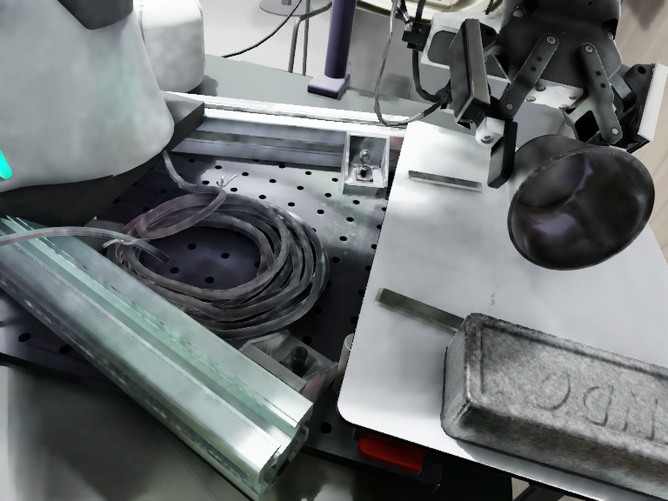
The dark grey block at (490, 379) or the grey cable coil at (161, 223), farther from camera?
grey cable coil

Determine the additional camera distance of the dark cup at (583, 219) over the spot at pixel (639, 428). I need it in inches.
3.5

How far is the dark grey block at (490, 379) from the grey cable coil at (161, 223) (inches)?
9.3

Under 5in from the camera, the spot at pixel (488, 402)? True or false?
False.

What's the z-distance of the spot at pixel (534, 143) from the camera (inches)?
10.6

